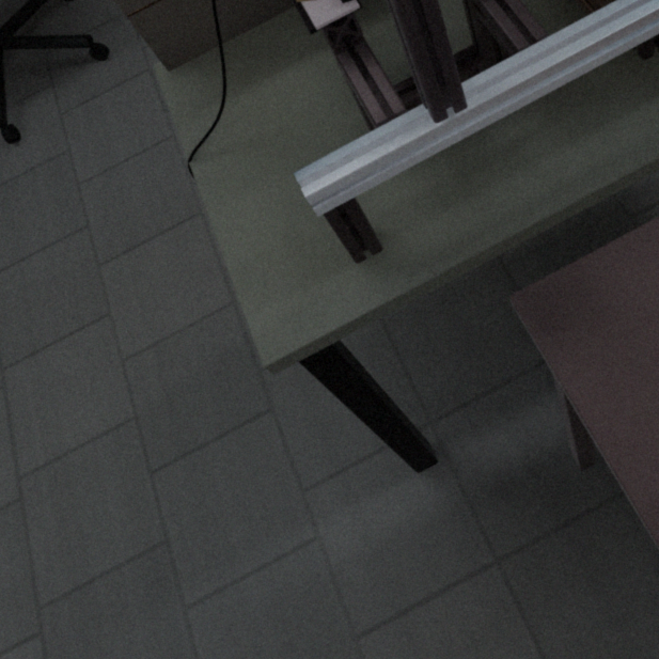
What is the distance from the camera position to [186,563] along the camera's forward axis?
1670 mm

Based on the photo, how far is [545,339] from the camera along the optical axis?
32.06 inches

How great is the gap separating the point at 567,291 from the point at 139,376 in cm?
129.6

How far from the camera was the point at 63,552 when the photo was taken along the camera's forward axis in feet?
5.84

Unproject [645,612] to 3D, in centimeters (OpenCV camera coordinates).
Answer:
(56.5, 50.2, 132.5)

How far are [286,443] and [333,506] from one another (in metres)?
0.18

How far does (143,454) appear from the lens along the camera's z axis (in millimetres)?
1808

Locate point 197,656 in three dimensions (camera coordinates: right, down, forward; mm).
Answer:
(-247, 632, 1587)

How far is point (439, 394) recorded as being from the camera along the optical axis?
1615 millimetres

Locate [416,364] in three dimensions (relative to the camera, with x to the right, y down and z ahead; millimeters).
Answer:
(196, 75, 1660)

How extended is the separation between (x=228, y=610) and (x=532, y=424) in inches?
28.02

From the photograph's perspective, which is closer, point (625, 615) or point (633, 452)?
point (633, 452)

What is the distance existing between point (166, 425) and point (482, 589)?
0.80m

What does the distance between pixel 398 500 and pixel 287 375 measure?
1.287ft

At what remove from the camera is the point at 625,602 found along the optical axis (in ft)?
4.41

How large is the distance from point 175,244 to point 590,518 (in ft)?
4.03

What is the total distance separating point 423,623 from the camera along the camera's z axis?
145.6cm

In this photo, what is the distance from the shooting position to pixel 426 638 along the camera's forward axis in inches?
56.85

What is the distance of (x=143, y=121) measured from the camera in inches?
88.73
